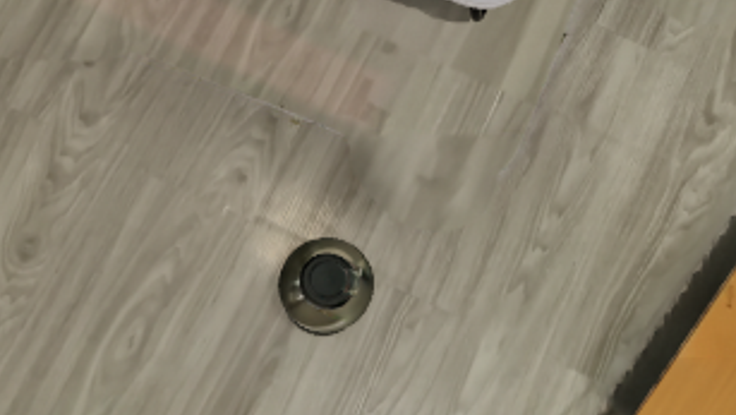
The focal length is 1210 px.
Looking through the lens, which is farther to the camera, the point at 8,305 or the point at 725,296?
the point at 8,305

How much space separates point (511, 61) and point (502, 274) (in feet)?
0.966

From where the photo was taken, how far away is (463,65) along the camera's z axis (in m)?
1.668

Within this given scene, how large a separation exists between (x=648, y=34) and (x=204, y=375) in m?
0.763

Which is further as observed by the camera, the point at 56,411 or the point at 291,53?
the point at 291,53

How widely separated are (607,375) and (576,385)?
0.144ft

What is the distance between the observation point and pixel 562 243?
5.364 ft

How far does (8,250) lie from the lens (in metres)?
1.586

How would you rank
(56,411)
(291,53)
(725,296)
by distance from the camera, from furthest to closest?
1. (291,53)
2. (56,411)
3. (725,296)

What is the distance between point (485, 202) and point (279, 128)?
29.5 cm

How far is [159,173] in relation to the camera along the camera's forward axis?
1.616 m

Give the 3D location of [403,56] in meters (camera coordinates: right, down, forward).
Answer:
(0.049, -0.206, 1.665)

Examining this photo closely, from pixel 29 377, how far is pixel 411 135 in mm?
596

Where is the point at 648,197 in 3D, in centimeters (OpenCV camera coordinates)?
(38.0, -1.3, 165.3)

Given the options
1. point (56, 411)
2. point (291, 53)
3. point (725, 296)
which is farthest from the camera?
point (291, 53)

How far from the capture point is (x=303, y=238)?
1.613 m

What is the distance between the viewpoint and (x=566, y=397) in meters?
1.600

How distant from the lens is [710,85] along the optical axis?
66.36 inches

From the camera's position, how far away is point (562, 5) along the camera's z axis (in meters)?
1.691

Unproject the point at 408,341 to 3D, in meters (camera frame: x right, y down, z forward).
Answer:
(0.054, 0.177, 1.599)

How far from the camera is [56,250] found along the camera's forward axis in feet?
5.216

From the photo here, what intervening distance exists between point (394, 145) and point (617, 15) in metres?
0.361
